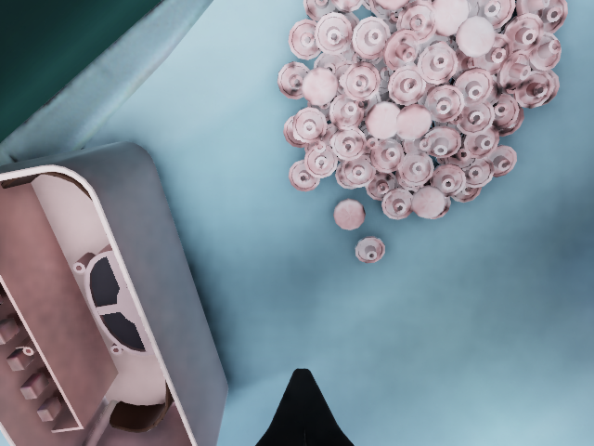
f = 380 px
| the pink disc near (375, 253) to the brown strap near (122, 411) straight line | 0.19 meters. |
| viewer distance to the brown strap near (122, 411) | 0.24 meters. |
